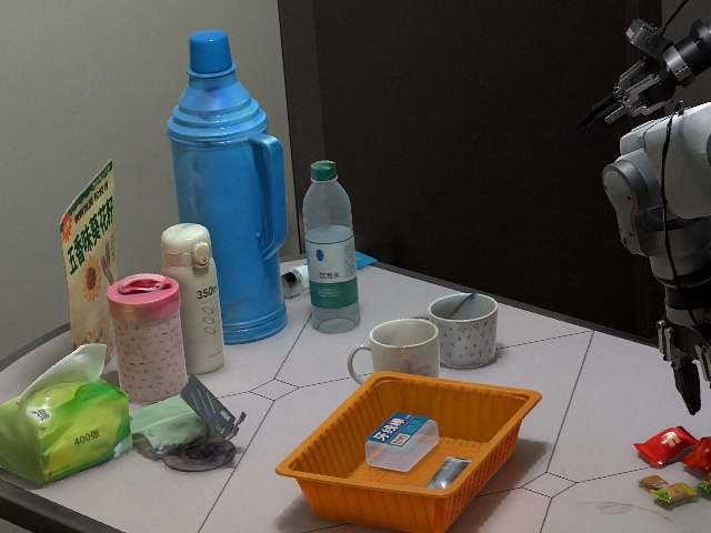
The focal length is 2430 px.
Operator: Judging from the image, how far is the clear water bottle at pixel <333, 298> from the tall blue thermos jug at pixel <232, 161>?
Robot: about 0.22m
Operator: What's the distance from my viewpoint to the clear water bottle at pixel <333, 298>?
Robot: about 2.99m
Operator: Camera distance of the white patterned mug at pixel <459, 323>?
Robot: about 2.85m
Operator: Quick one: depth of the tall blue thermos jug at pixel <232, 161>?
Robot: about 2.92m
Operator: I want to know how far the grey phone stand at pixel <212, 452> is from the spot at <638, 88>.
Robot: about 0.71m
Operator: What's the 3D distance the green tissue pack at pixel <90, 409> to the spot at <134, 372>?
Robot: about 0.16m
